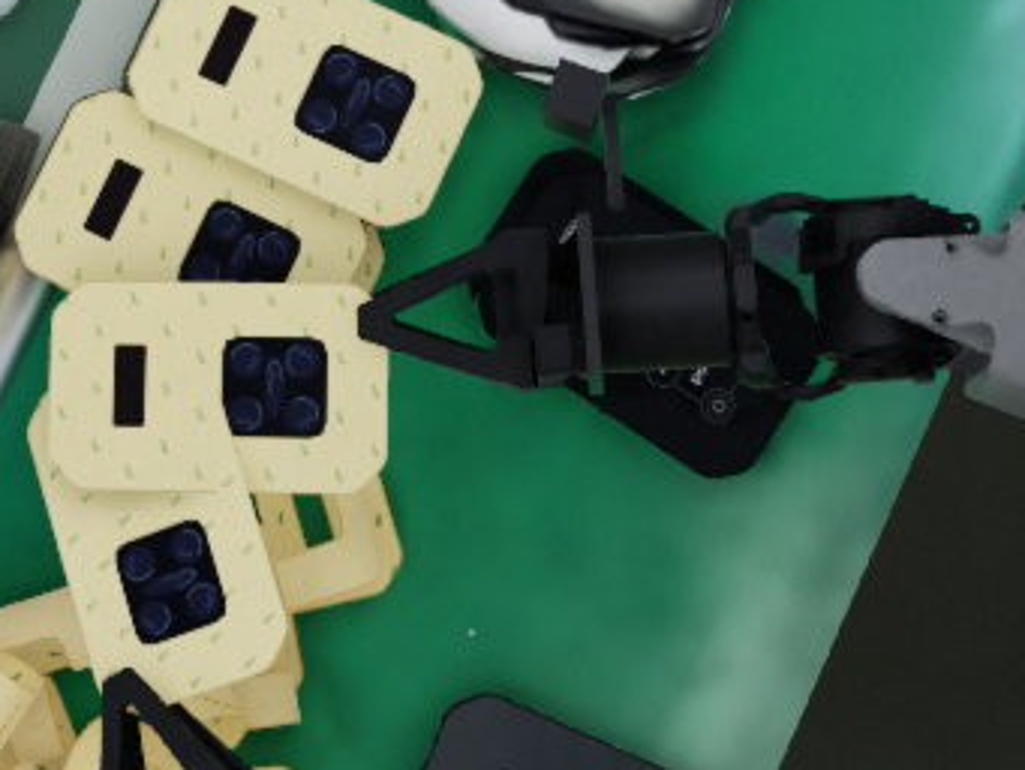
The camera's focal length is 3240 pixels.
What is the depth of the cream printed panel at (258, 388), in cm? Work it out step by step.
True span: about 14.6 cm
Edge pixels: (48, 385), (387, 390)
Span in the image = sqrt((387 - 48)^2 + (390 - 385)^2) = 339 px
Distance = focal length * true span / span in the image = 3240 * 14.6 / 339 = 139.5 cm
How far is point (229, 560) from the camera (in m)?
1.371
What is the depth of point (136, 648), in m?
1.379
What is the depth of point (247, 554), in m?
1.369
